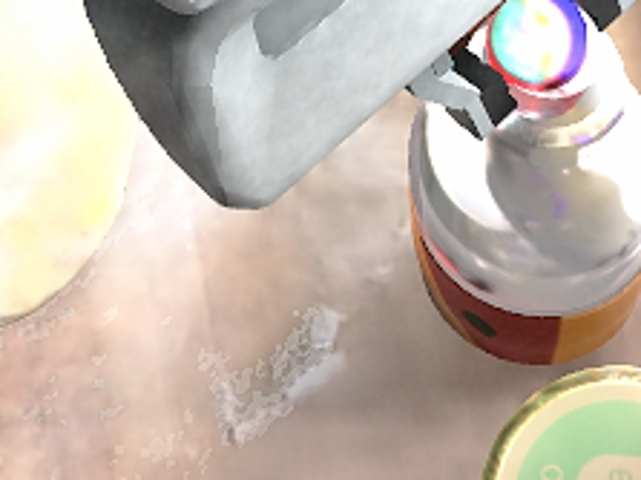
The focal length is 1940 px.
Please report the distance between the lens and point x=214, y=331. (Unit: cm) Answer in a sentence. It's 75.3 centimeters away.
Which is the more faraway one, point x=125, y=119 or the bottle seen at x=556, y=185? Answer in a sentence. Point x=125, y=119 is more distant.
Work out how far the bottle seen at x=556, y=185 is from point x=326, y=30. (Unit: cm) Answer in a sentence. I get 12.3 centimeters.
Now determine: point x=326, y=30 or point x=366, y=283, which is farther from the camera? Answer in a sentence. That would be point x=366, y=283.
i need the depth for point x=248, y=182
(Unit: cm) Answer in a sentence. It's 48.4 centimeters away.
